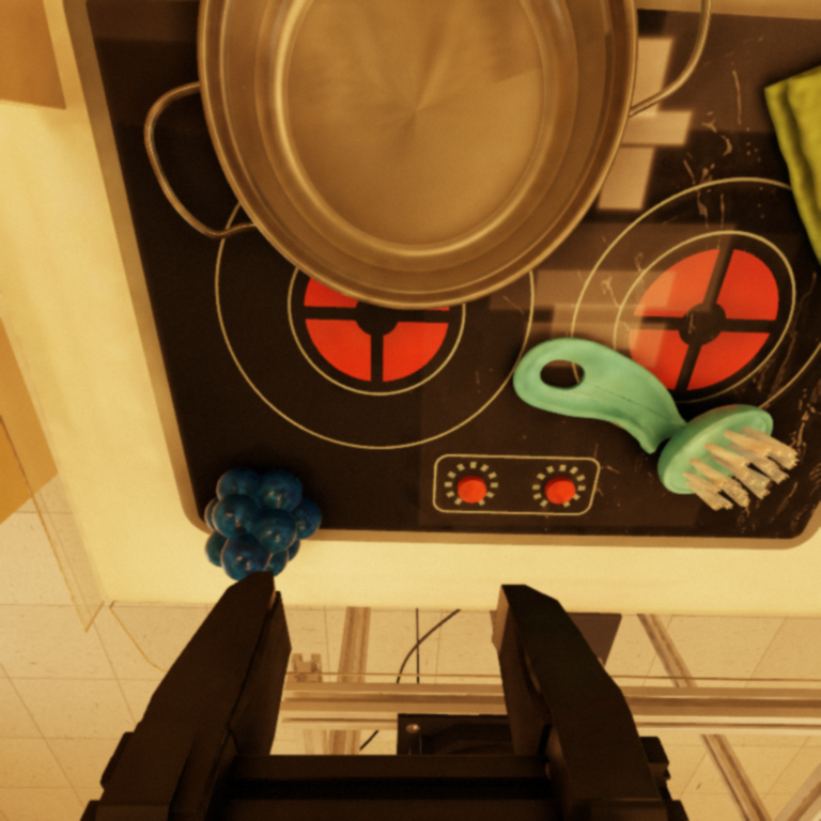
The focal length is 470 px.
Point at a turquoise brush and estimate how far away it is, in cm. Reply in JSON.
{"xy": [703, 460], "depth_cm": 16.9}
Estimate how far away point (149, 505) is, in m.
0.20
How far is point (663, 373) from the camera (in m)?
0.17
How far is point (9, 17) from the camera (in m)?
0.12
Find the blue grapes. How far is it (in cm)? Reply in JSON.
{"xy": [249, 535], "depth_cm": 17.5}
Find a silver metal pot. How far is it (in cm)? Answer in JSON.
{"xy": [429, 93], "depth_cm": 13.1}
